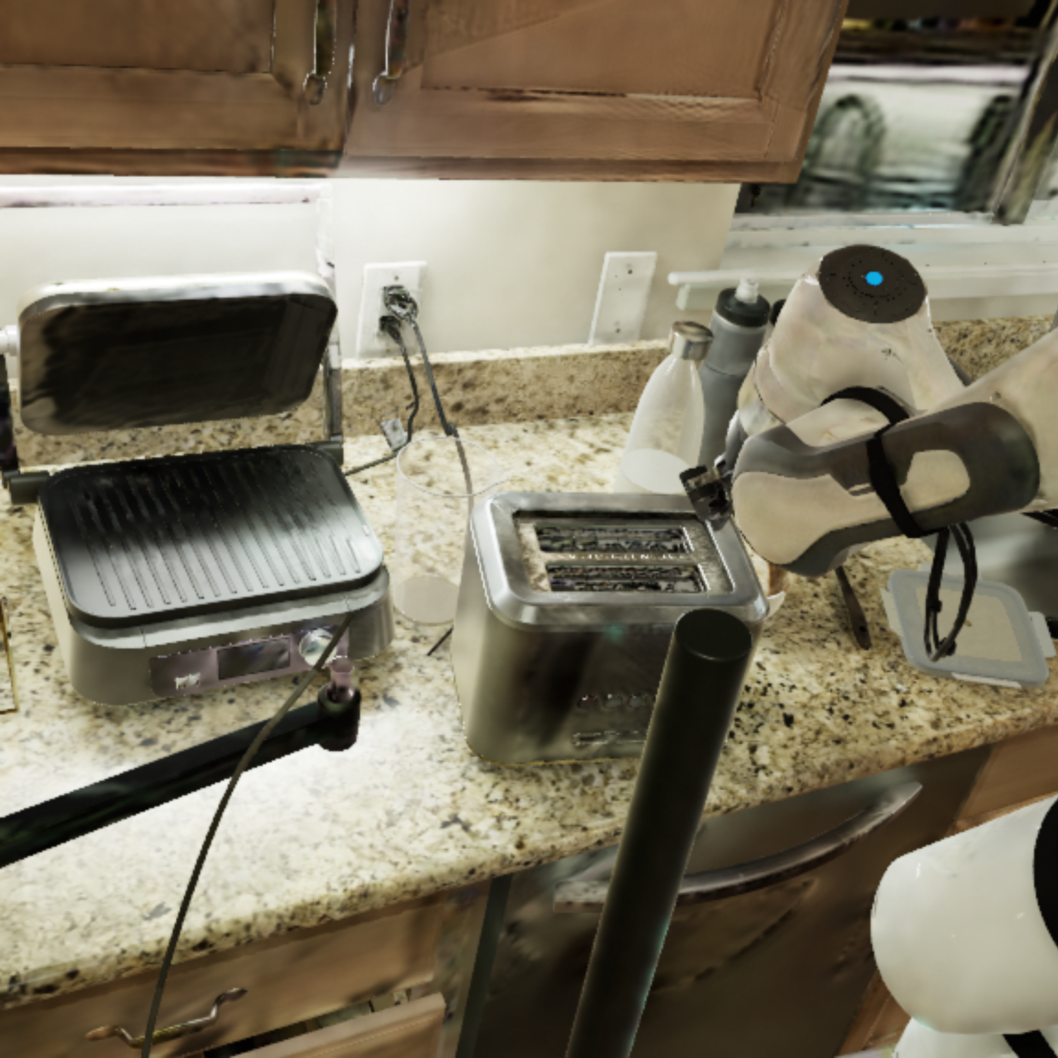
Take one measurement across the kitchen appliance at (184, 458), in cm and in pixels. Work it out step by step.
Physical size ≈ 49.2 cm
Endpoints: (144, 183), (218, 687)
Size in the image = √((218 − 144)² + (687 − 183)²) = 509 px
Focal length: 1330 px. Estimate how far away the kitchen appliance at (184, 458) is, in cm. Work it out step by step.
Distance = focal length × physical size / size in the image = 1330 × 49.2 / 509 = 128.6 cm
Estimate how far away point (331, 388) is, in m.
1.419
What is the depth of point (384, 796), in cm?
118.4
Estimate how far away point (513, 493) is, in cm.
123.9
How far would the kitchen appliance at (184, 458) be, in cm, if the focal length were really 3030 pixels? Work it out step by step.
Distance = focal length × physical size / size in the image = 3030 × 49.2 / 509 = 292.9 cm
